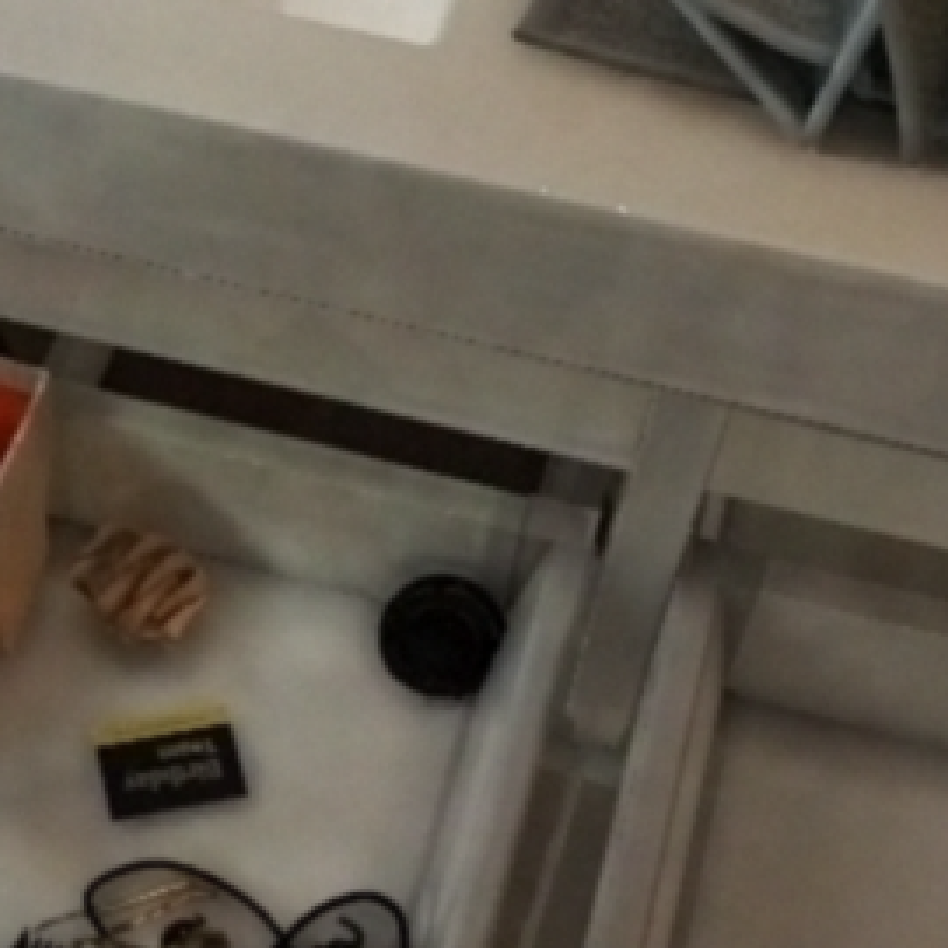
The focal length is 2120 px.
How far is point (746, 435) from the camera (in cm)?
70.6
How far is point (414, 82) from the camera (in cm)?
62.8
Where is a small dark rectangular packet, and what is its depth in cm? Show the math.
Position in the image: (148, 760)
Endpoints: (102, 776), (237, 750)
Size in pixels = sqrt((237 - 102)**2 + (776 - 750)**2) = 137 px
Physical size ~ 5.2 cm
Distance = focal length * physical size / size in pixels = 2120 * 5.2 / 137 = 80.5 cm
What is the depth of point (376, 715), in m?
0.810
